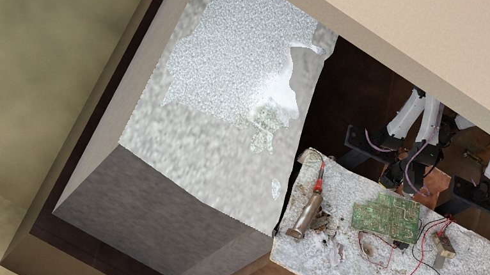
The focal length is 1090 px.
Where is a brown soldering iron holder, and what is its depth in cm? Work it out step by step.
Location: (297, 231)
Edge pixels: (293, 237), (321, 195)
Apparent size = sqrt((321 - 293)^2 + (237 - 195)^2) = 50 px
Real size: about 16.9 cm
Depth = focal length * real size / apparent size = 1090 * 16.9 / 50 = 368.4 cm
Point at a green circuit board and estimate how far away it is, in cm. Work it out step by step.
Location: (400, 215)
Edge pixels: (353, 209), (418, 228)
Apparent size = sqrt((418 - 353)^2 + (228 - 209)^2) = 68 px
Real size: about 23.7 cm
Depth = focal length * real size / apparent size = 1090 * 23.7 / 68 = 379.9 cm
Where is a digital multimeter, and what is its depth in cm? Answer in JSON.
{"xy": [448, 252], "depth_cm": 380.6}
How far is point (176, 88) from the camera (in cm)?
357.6
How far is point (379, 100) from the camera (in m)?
4.98
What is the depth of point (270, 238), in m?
3.57
